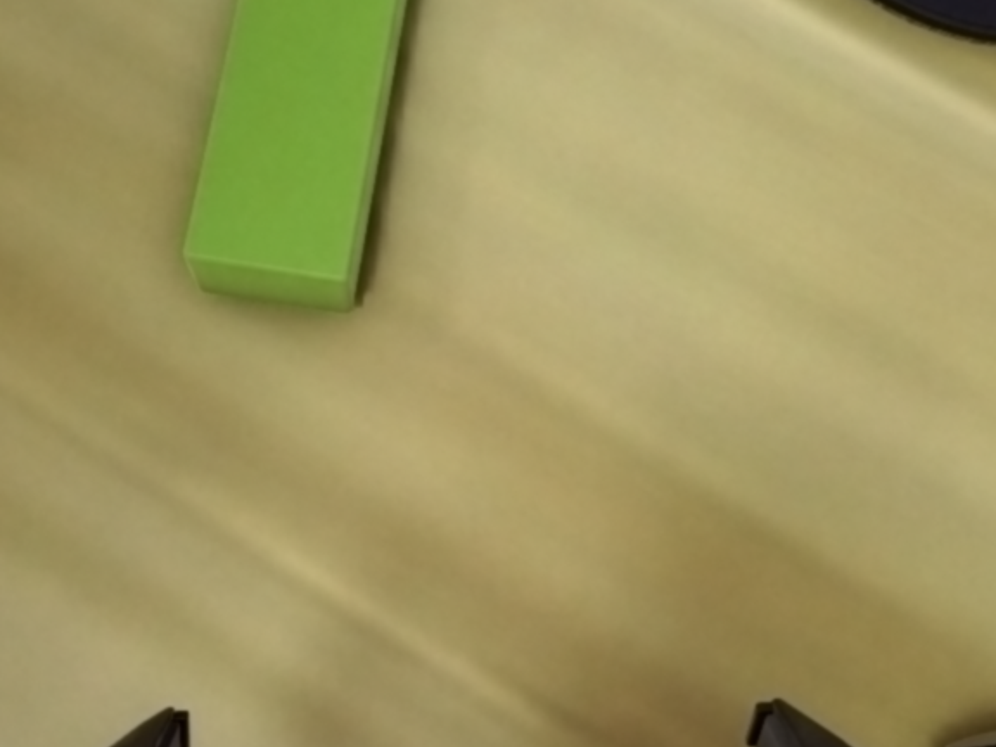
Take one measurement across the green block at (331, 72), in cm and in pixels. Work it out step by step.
Real span ≈ 2.5 cm
Endpoints: (226, 54), (392, 83)
Span in pixels = √((392 - 226)² + (83 - 54)²) = 169 px
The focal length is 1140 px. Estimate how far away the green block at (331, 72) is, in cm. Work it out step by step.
Distance = focal length · real span / span in pixels = 1140 · 2.5 / 169 = 16.9 cm
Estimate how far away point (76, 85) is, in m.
0.18
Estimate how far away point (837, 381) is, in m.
0.17
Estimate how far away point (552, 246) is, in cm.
17.5
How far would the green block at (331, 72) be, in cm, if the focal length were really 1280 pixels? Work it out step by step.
Distance = focal length · real span / span in pixels = 1280 · 2.5 / 169 = 18.9 cm
